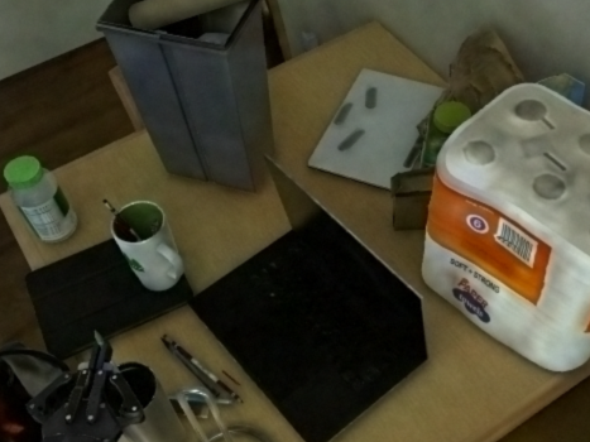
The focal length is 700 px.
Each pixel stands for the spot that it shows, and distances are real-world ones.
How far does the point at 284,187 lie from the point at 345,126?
35.7 cm

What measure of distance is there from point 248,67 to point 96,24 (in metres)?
0.236

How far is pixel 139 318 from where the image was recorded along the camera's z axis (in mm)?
1180

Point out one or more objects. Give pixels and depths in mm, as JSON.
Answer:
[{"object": "black laptop", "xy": [311, 306], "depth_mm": 1160}]

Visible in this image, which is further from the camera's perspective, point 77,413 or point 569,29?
point 569,29

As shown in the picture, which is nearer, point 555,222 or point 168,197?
point 555,222

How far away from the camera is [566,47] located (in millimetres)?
1121

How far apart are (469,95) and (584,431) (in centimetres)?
60.3

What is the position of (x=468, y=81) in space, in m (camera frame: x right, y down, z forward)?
(0.302, -0.243, 1.223)

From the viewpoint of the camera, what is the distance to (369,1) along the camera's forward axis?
63.46 inches

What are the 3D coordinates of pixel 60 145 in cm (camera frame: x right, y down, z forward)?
(-83.6, -26.6, 257.4)

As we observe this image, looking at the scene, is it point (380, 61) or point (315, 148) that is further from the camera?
point (380, 61)

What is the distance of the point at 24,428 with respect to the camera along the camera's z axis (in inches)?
44.26

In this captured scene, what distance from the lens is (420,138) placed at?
137.5 cm

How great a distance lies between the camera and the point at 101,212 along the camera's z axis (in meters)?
1.344

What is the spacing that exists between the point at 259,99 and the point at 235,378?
47.9 cm

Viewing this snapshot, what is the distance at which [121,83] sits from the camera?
4.702 feet

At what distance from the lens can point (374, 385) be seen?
106.4 centimetres
